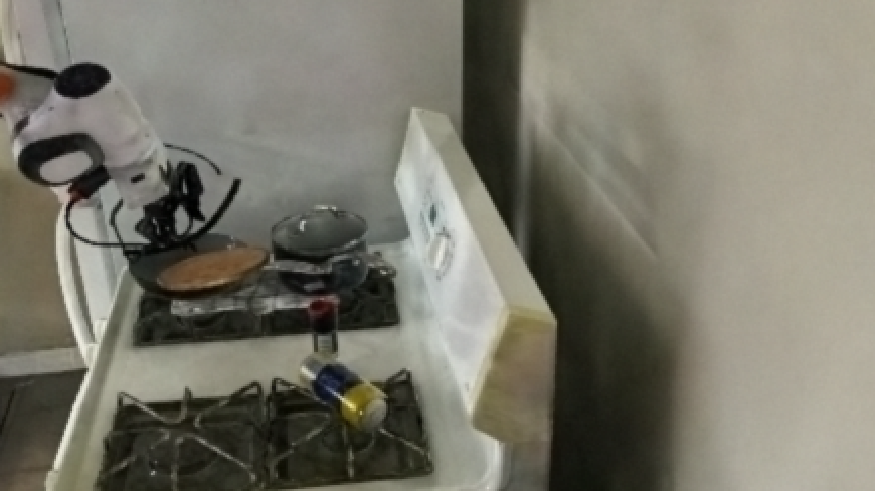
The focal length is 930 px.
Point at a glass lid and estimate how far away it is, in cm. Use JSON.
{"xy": [353, 230], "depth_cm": 154.7}
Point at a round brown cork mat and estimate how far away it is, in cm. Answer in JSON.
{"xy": [184, 274], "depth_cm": 151.2}
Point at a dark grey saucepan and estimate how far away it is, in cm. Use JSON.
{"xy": [344, 262], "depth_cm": 151.9}
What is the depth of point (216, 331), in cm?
157.9
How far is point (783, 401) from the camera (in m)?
0.87
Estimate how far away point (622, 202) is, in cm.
124.4
